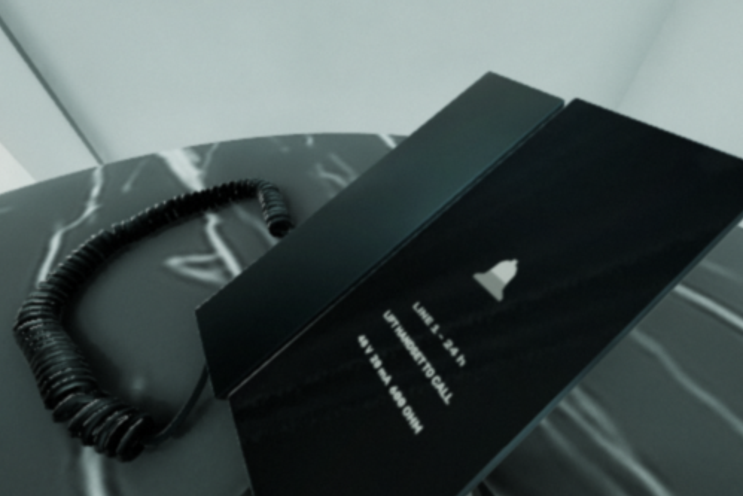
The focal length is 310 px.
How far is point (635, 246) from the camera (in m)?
0.100
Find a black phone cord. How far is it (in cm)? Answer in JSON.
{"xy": [45, 361], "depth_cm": 14.1}
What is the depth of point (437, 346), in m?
0.104
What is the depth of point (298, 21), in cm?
43.6
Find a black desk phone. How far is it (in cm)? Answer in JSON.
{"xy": [588, 267], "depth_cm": 10.1}
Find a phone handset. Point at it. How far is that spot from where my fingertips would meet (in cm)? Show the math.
Where the fingertips would meet: pixel (368, 470), depth ≈ 11.7 cm
Phone handset: pixel (396, 197), depth ≈ 14.0 cm
Forward = object depth − fingertip depth = 14.0 − 11.7 = 2.3 cm
Right of the fingertips ≈ 1.2 cm
Down from the fingertips ≈ -10.4 cm
Distance = √(forward² + right² + down²) = √(2.3² + 1.2² + (-10.4)²) = 10.7 cm
